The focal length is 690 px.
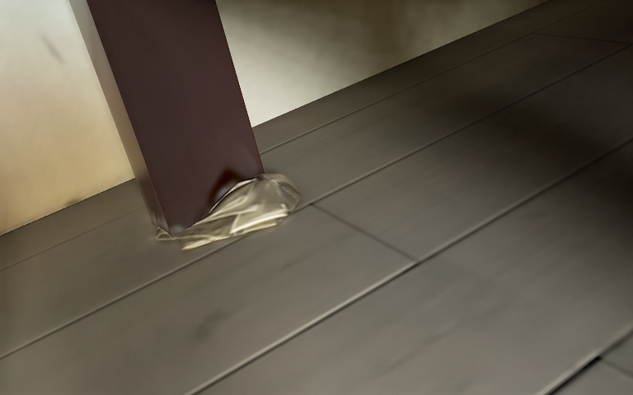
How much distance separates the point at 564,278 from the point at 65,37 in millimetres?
545

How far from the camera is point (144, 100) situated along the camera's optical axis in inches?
23.13

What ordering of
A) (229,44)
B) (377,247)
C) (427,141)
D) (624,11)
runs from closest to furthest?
(377,247)
(427,141)
(229,44)
(624,11)

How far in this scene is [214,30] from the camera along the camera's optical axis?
0.61m

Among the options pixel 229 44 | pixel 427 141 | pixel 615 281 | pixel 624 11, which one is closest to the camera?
pixel 615 281

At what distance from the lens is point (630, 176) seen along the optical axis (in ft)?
1.83

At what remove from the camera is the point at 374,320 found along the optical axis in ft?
1.53

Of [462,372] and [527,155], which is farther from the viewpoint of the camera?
[527,155]

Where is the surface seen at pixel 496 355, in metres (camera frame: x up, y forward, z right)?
(-0.094, 0.410, 0.106)

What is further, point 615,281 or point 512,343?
point 615,281

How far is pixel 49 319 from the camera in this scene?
56.1 cm

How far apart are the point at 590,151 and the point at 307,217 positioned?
256mm

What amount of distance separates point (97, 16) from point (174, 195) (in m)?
0.17

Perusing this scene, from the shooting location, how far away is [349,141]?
2.471 feet

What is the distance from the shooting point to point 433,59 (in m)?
0.95

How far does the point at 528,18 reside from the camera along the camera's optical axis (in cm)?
101.9

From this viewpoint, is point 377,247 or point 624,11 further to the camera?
point 624,11

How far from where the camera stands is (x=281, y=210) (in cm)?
63.1

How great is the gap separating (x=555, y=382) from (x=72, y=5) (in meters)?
0.47

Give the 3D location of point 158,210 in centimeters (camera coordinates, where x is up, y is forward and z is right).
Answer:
(-1.2, 63.6, -14.5)

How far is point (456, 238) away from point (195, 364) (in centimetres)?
21.6

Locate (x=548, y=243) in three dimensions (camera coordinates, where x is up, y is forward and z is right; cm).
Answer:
(-3.4, 49.9, 16.7)

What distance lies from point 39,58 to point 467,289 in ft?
1.64
